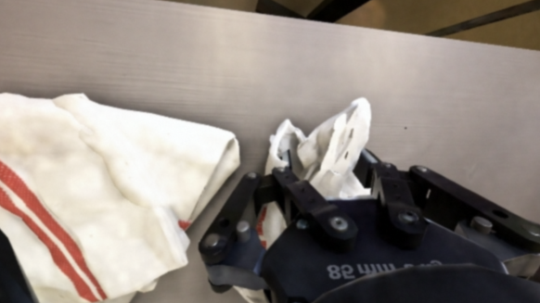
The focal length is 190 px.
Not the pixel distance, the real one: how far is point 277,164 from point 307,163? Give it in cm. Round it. 3
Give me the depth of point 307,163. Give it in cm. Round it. 15
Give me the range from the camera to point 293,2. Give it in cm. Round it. 91
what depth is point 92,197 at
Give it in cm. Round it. 14
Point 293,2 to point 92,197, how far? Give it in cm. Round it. 112
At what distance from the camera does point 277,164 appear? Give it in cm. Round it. 13
